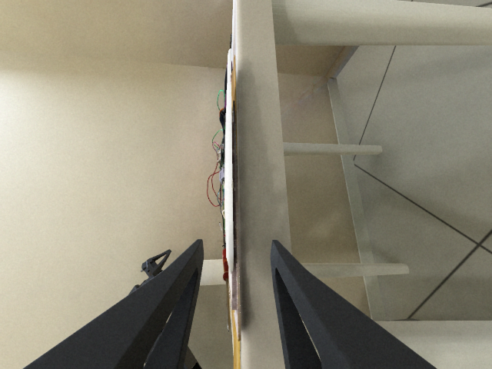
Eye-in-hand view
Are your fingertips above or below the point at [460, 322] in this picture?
above
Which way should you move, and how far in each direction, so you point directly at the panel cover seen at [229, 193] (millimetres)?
5 left, 24 up
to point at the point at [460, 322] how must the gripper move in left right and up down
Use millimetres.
268 right, 166 down
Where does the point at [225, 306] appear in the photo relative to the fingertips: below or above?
below
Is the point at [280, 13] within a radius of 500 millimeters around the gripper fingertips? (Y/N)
Y
